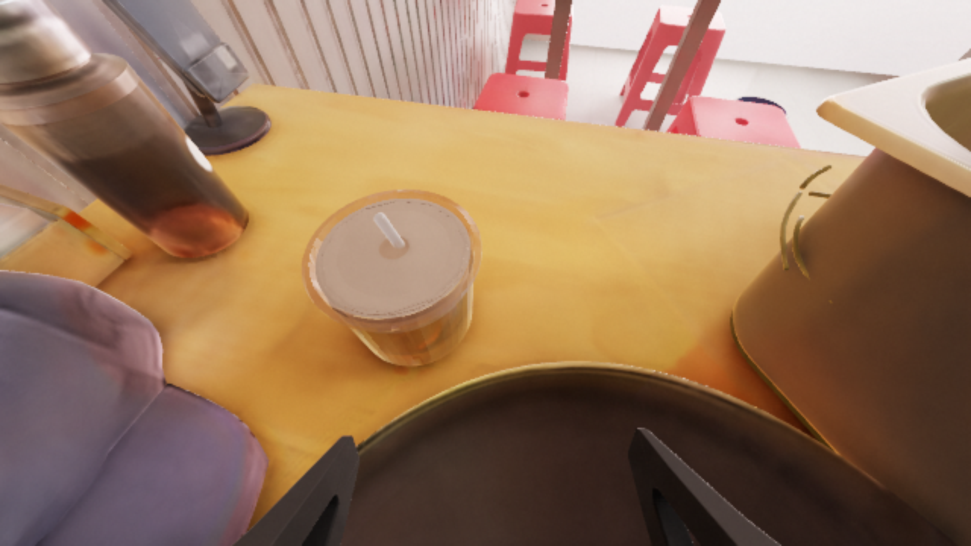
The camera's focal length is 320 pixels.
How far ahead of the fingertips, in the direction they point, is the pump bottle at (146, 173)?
about 5.6 inches
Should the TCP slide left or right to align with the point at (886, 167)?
right
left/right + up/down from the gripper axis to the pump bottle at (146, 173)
left by 8.6 inches, then up by 2.3 inches
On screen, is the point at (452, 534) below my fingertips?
yes
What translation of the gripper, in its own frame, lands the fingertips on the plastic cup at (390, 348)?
left by 2.2 inches, then down by 0.9 inches, then forward by 2.9 inches
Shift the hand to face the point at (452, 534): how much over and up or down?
left by 0.7 inches, then down by 3.6 inches
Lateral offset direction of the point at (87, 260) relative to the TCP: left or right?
left
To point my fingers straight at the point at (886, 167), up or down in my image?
up
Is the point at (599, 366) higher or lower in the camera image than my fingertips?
higher
